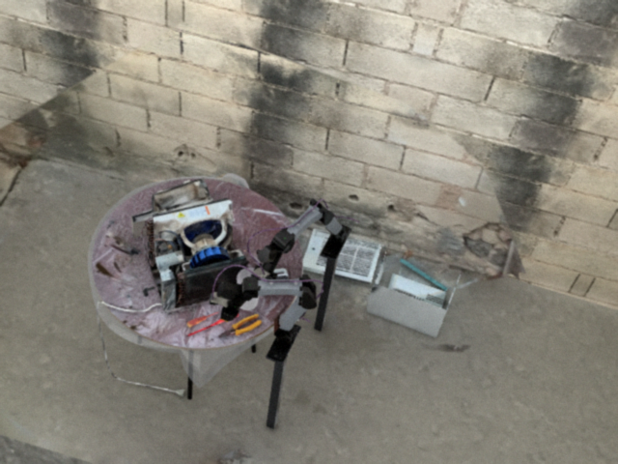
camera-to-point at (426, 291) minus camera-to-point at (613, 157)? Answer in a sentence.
Depth-wise, the point at (426, 291) exceeds the point at (613, 157) by 0.80 m.
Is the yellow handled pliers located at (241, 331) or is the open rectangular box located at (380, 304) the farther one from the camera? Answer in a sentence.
Measured from the camera, the farther of the yellow handled pliers located at (241, 331) and the open rectangular box located at (380, 304) is the open rectangular box.
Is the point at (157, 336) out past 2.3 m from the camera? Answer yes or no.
yes
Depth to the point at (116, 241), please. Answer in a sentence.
The distance between the lens and the point at (116, 241) is 4.65 m.
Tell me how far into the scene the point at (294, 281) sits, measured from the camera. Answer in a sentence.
Measured from the camera, the point at (294, 281) is 4.05 m away.
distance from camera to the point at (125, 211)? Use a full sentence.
The distance from the camera to the point at (125, 211) comes out to 4.77 m.
